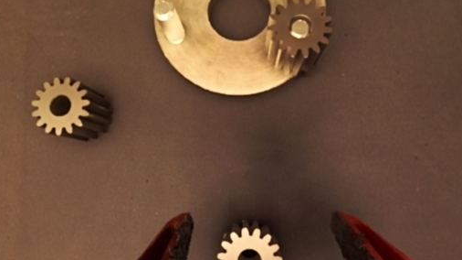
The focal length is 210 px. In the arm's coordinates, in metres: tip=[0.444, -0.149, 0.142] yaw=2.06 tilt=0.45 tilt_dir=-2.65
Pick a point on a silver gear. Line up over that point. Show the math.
Silver gear: pixel (226, 253)
Spot straight below the gripper: (256, 205)
Offset right in the image ≈ -0.022 m
Offset up in the image ≈ -0.027 m
Image right, in the arm's axes = (cos(yaw), sin(yaw)) = (cos(2.06), sin(2.06)) = (-0.470, 0.883)
Image up, in the arm's axes = (-sin(yaw), cos(yaw)) = (-0.883, -0.470)
Move = offset right × image right + offset up × image up = -0.022 × (-0.470, 0.883) + (-0.027) × (-0.883, -0.470) = (0.034, -0.007) m
New position = tip + move = (0.444, -0.149) + (0.034, -0.007) = (0.478, -0.156) m
Distance to move = √(0.034² + (-0.007)²) = 0.035 m
Lined up to begin with (within 0.02 m)? 0.035 ≥ 0.02, so no
